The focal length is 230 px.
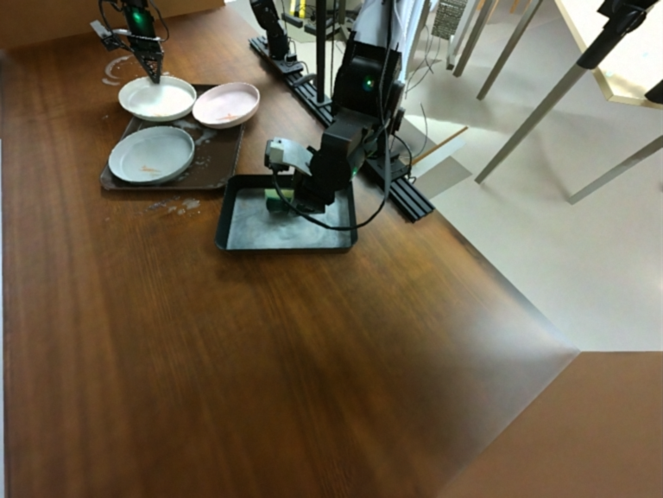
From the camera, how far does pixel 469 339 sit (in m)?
0.402

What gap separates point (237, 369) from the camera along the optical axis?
370 mm

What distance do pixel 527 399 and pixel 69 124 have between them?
1.188 metres

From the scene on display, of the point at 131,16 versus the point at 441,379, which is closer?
the point at 441,379

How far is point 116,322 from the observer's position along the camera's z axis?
396 millimetres

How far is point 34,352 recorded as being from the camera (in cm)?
37.2

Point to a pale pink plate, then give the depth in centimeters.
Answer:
(228,112), 63.7 centimeters

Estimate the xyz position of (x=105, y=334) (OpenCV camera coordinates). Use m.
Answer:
(-0.380, 0.143, 0.387)

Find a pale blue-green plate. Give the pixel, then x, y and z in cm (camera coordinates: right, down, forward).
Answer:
(140, 150), at (-47.6, -24.4, 57.2)

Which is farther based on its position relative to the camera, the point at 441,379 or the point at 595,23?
the point at 595,23

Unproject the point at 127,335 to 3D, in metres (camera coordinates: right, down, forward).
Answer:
(-0.344, 0.145, 0.388)

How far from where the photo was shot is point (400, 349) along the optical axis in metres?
0.391

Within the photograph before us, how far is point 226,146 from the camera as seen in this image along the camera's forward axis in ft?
1.948

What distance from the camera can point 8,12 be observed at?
72.9 cm

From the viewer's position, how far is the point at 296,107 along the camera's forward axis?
26.80 inches

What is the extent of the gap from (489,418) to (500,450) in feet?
0.135

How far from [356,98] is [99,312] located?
21.34 inches

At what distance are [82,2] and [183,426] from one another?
1.349 m

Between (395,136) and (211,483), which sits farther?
(395,136)
